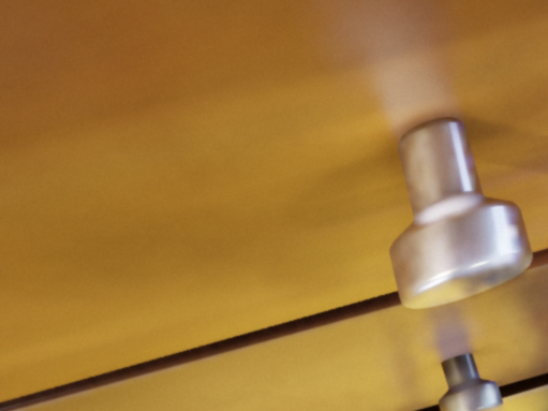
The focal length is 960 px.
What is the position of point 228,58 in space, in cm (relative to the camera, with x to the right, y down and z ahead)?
(-0.3, -1.1, 7.3)

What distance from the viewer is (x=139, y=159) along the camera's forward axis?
8.6cm

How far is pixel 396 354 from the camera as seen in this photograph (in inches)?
8.07

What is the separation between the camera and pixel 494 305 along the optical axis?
181 millimetres

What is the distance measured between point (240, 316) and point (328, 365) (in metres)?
0.06

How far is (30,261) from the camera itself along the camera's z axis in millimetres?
103

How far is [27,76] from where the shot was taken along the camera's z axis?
2.76 inches

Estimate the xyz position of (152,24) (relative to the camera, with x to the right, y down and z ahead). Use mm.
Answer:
(-8, -12, 67)

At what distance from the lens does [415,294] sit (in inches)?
3.40

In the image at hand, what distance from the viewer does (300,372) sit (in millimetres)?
197

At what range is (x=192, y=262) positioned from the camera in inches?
4.55

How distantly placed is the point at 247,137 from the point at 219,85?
0.01 m

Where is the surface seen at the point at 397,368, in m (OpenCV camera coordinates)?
(0.029, 0.038, 0.223)

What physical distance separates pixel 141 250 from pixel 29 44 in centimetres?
4.4

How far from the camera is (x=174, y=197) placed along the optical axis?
9.6cm

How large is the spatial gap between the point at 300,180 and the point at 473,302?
8.3 centimetres

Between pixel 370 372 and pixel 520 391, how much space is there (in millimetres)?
123
